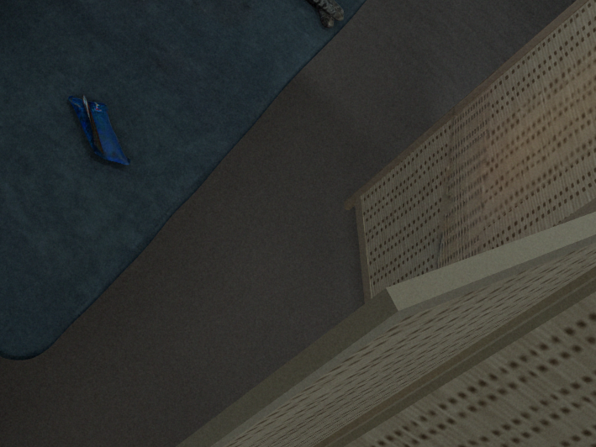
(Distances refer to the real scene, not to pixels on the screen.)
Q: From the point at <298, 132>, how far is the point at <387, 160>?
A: 0.31 m
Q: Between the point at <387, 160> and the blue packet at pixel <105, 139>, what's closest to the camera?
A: the blue packet at pixel <105, 139>
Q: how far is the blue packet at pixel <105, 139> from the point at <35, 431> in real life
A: 0.81 m
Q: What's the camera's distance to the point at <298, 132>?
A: 3.14 m
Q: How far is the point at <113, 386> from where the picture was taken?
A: 2.46 m
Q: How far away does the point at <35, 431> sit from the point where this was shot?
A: 2.32 m
